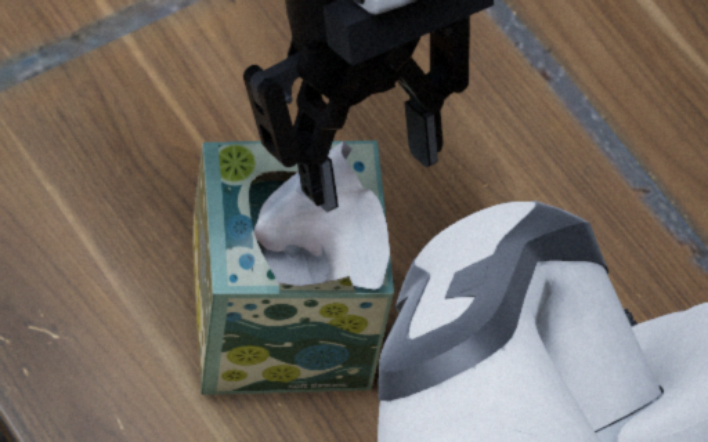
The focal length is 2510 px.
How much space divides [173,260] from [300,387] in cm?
12.9

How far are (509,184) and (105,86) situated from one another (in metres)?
0.287

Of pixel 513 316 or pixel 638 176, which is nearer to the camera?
pixel 513 316

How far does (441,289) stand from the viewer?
1.088m

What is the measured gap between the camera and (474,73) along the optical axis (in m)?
1.771

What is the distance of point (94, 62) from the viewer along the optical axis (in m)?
1.746

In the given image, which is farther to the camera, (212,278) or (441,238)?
(212,278)

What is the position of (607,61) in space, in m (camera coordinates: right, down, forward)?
(0.181, -0.114, 1.788)

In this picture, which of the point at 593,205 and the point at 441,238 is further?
the point at 593,205

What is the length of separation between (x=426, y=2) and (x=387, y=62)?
0.330 feet

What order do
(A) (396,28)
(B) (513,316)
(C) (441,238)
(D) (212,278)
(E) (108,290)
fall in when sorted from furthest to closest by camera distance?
1. (E) (108,290)
2. (D) (212,278)
3. (A) (396,28)
4. (C) (441,238)
5. (B) (513,316)

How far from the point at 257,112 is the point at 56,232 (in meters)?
0.305

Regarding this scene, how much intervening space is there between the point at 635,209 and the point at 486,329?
74.0 cm

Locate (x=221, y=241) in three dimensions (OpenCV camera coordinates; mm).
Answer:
(-80, 12, 1528)

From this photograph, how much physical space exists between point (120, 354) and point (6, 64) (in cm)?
24.2

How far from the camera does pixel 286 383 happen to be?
5.288 feet

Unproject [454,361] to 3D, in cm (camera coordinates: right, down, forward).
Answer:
(4.0, 5.5, 98.9)

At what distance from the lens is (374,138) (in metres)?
1.735

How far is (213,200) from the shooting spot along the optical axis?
60.75 inches

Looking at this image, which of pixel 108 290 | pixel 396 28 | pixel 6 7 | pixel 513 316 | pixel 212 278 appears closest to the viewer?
pixel 513 316

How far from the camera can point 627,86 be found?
177.8 cm

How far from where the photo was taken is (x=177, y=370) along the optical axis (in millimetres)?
1626

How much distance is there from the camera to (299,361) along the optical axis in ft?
5.208
